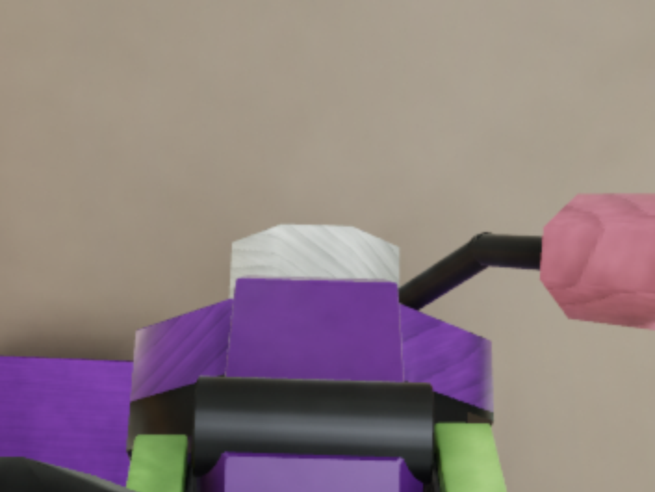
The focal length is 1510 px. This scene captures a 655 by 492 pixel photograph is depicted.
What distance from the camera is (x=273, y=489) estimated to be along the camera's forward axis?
6.87 inches

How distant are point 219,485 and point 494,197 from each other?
0.29 meters

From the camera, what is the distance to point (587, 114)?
454 millimetres

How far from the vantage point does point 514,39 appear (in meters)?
0.46

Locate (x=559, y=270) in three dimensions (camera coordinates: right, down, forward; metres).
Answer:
(0.031, 0.003, 0.200)

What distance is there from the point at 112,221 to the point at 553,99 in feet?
0.45

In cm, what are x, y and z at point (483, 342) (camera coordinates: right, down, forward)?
(2.7, 1.7, 26.2)

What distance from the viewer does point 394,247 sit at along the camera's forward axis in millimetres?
287

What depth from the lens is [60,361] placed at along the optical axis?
1.424ft

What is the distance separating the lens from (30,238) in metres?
0.45

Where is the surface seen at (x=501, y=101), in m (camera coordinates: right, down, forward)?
(0.053, -0.044, 0.454)

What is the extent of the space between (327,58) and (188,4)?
1.80 inches

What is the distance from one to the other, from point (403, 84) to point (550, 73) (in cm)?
4.5

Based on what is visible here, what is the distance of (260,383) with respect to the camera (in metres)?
0.18

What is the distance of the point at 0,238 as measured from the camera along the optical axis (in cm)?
45.0

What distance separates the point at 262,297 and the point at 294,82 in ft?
0.85

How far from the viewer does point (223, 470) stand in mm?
175
